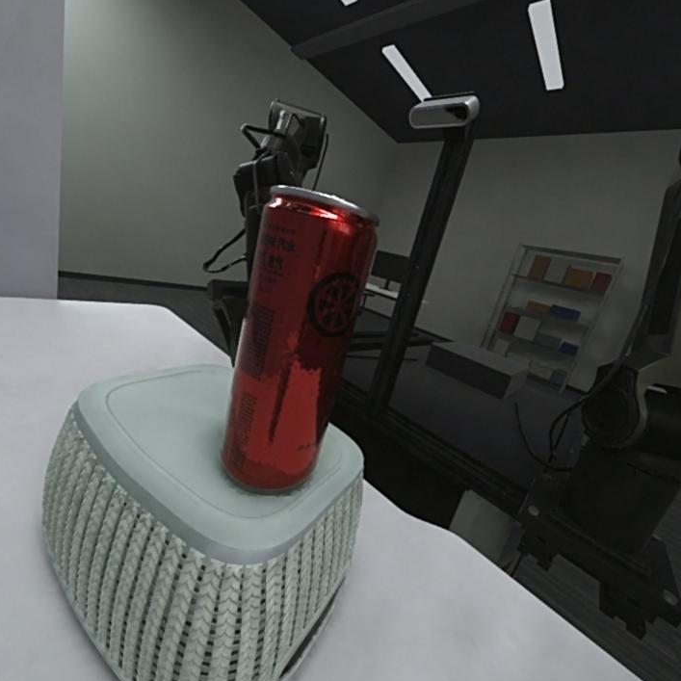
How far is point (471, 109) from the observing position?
1.154ft

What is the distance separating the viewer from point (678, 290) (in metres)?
0.257

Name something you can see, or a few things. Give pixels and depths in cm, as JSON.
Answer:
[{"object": "red drink can", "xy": [268, 414], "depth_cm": 14.3}, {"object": "green basket", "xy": [150, 463], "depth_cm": 16.0}]

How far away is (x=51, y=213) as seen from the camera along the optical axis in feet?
1.949

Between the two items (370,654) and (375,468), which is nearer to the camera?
(370,654)

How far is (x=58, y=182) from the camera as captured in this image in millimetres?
585

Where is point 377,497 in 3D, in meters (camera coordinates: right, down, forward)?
(0.040, 0.168, 0.324)

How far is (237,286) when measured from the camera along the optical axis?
33.2cm

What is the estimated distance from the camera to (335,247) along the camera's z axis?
0.124 metres

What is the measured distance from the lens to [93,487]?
0.526 feet

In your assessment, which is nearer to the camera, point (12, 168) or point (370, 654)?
point (370, 654)

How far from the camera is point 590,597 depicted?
1138mm

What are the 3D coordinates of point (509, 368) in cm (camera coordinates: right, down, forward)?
(47.1, 7.7, 82.4)

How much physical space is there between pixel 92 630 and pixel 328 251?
0.751 feet

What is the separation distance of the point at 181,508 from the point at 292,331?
3.78 inches

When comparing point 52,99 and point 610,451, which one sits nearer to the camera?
point 610,451

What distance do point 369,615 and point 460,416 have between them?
44.7 cm

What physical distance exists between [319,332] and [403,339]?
0.370m
